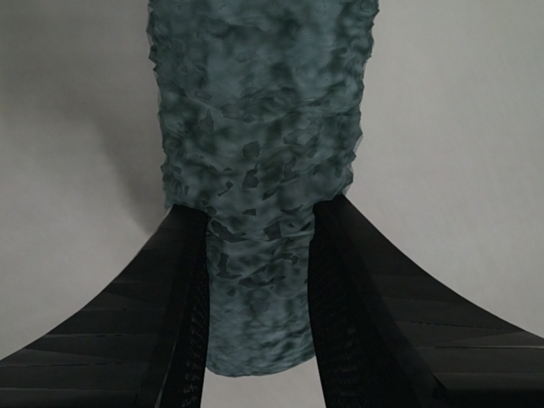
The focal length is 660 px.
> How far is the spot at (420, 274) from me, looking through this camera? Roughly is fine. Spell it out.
four inches
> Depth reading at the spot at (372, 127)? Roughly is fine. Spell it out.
eight inches
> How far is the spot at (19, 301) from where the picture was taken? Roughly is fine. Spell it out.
eight inches
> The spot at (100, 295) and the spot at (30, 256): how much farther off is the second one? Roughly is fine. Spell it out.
four inches
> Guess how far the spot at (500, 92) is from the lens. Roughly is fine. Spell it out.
eight inches
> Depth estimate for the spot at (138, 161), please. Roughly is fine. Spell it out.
seven inches
